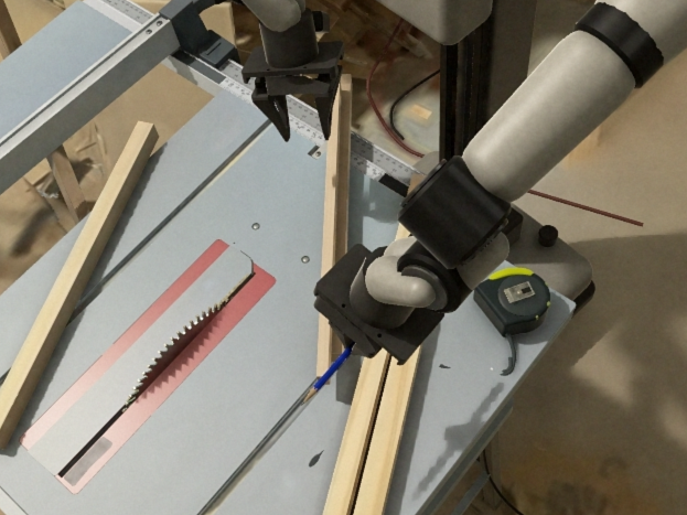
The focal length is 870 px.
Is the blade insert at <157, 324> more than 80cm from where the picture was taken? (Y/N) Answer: Y
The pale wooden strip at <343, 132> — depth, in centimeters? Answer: roughly 111.5cm
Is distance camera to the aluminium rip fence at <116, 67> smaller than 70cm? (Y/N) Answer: N
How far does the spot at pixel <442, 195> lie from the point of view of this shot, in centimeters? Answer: roughly 59.2cm
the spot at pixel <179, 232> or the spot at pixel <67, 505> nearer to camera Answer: the spot at pixel <67, 505>
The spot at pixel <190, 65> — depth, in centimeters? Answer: roughly 124.1cm
